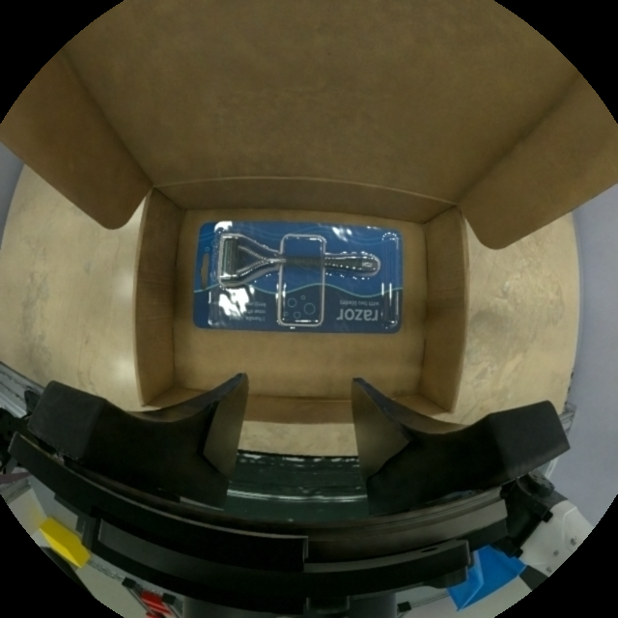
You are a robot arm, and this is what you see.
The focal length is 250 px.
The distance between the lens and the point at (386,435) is 7.7 cm.
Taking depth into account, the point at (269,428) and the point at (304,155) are 24.0 cm apart.
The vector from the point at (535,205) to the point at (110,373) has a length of 40.4 cm.
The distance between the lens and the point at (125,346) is 21.8 cm.
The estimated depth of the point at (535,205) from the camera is 9.1 cm.
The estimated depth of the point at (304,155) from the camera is 14.1 cm.
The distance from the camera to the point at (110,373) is 21.6 cm.
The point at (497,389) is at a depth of 24.6 cm.
